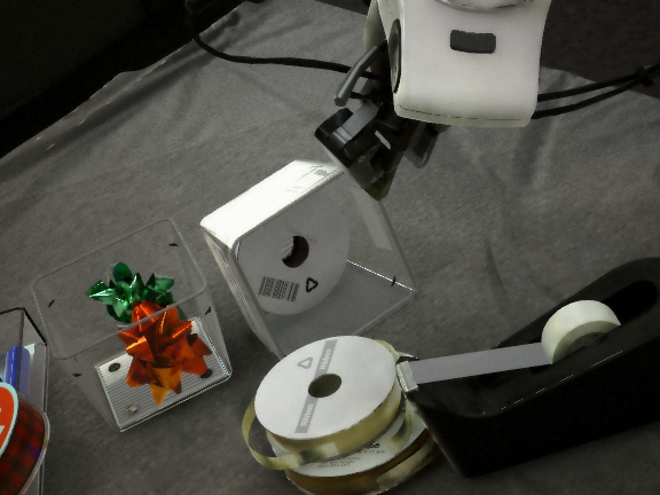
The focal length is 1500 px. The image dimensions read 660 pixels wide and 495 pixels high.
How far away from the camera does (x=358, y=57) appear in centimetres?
122.3

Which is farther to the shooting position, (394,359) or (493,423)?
(394,359)

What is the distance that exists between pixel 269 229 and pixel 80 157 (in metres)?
0.354

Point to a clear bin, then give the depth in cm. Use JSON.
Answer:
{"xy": [107, 370], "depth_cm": 88.9}

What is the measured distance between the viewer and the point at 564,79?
109.3 centimetres

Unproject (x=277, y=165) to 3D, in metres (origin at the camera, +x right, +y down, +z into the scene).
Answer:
(-0.039, -0.061, 1.126)

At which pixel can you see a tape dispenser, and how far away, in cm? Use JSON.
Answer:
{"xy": [526, 423], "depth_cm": 77.8}

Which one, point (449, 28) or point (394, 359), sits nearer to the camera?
point (449, 28)

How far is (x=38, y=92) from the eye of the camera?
2.023 metres

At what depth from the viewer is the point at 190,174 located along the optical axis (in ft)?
3.798

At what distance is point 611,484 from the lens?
76.6 cm

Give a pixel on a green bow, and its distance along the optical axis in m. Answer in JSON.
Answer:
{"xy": [125, 301], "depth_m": 0.931}

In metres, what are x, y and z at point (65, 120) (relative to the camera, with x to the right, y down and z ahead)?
(-0.226, -0.108, 1.287)

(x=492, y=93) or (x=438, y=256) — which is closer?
(x=492, y=93)

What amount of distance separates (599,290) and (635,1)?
6.353 ft

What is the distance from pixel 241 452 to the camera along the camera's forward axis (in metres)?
0.878

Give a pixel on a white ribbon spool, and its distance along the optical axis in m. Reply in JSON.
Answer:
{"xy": [360, 391], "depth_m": 0.822}

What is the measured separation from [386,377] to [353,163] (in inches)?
4.93

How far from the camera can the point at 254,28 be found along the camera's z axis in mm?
1330

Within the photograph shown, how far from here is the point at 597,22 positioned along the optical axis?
103.28 inches

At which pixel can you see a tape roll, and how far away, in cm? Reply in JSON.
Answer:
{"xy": [571, 327], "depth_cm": 77.1}

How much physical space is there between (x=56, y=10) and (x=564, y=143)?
114.0 cm
